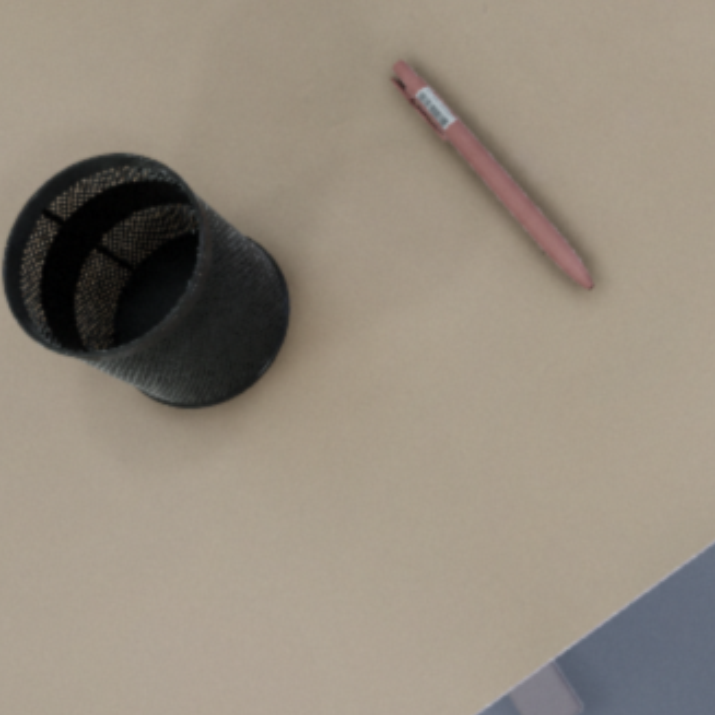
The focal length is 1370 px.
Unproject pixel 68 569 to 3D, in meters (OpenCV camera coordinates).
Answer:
(-0.122, 0.089, 0.625)

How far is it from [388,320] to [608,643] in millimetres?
896

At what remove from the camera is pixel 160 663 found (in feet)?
1.978

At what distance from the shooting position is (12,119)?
0.690 meters

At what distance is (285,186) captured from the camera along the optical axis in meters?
0.639

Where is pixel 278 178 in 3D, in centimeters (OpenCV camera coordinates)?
(-3.6, -8.3, 64.1)

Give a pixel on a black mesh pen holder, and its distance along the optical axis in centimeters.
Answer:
(171, 350), 55.2 centimeters

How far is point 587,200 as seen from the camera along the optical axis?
23.43 inches

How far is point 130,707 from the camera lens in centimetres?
60.2

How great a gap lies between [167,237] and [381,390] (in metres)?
0.130

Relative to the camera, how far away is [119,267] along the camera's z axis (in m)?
0.633

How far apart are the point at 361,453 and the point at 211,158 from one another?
162 millimetres

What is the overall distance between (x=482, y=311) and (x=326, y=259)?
0.252 ft

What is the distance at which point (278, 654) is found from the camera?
1.932 feet

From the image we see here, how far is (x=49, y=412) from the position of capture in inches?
25.41
